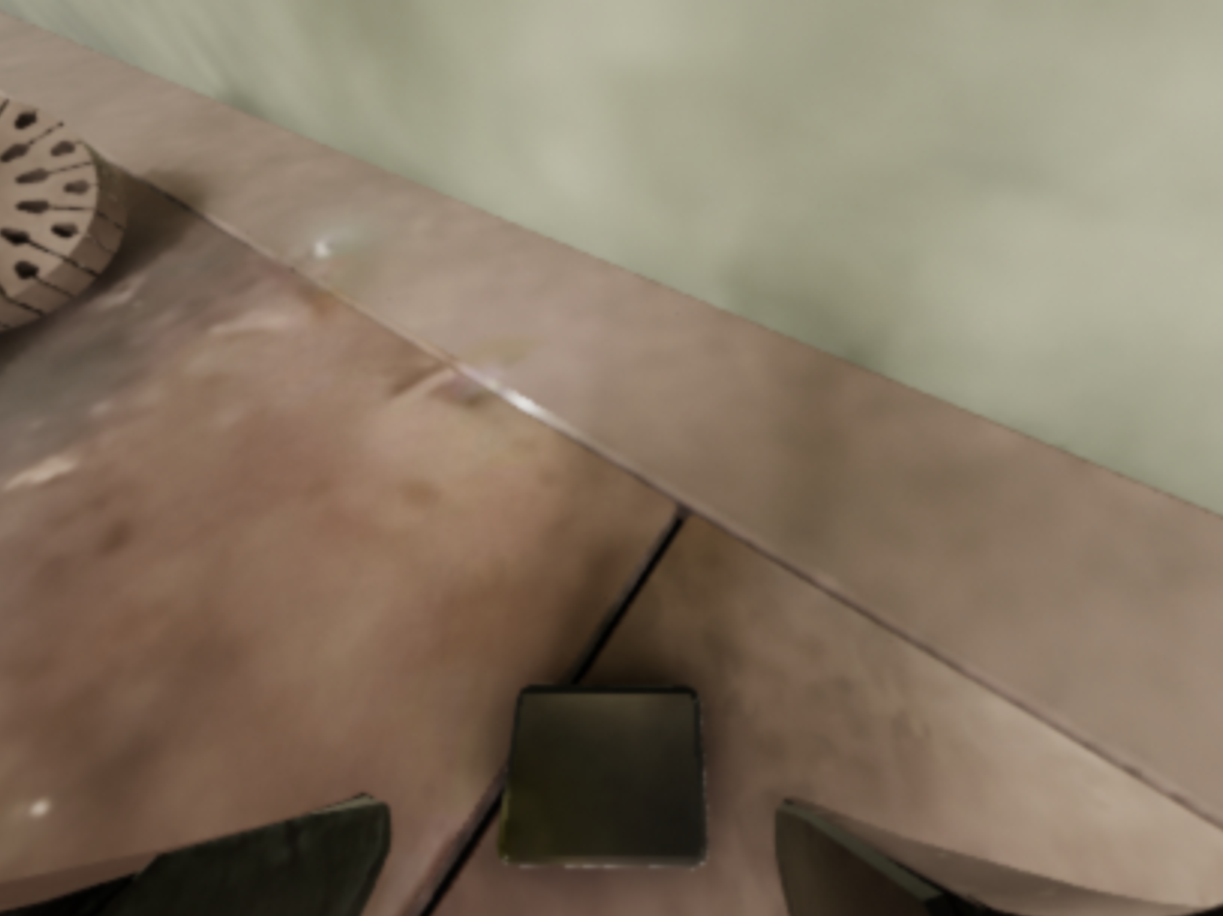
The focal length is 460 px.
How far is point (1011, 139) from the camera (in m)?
0.12
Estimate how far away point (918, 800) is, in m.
0.12
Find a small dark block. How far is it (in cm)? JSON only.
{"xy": [602, 794], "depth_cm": 10.3}
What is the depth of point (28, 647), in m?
0.14
